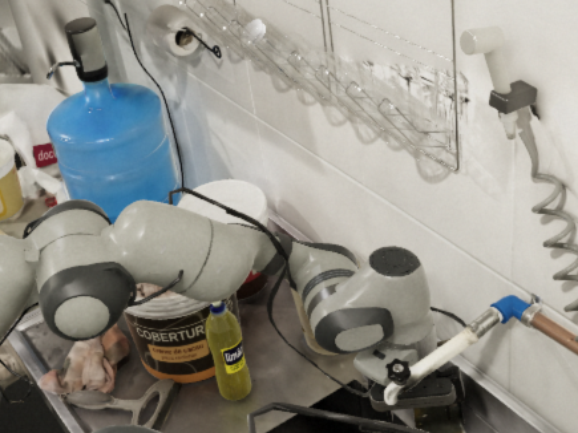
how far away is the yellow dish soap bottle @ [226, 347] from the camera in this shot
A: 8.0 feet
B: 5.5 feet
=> B
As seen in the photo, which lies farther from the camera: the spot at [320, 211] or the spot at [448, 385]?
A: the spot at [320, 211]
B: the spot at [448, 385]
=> A
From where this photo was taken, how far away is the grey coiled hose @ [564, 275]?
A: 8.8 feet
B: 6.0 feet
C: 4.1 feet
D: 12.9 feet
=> C
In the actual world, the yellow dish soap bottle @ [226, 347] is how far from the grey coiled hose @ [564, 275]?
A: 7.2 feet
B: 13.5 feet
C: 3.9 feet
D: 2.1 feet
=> D
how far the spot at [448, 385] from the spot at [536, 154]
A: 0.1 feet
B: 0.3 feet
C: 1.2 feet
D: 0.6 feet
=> C
